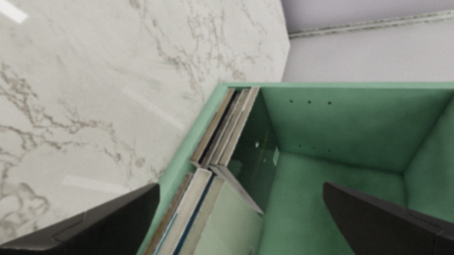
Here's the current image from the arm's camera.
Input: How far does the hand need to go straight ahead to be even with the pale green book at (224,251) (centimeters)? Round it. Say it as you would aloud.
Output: fourteen centimetres
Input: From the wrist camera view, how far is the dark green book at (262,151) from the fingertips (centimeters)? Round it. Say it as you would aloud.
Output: twenty-five centimetres
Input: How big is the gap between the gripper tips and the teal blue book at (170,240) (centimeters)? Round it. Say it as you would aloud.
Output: sixteen centimetres
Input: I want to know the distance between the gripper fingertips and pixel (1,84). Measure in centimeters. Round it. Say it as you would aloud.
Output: nineteen centimetres
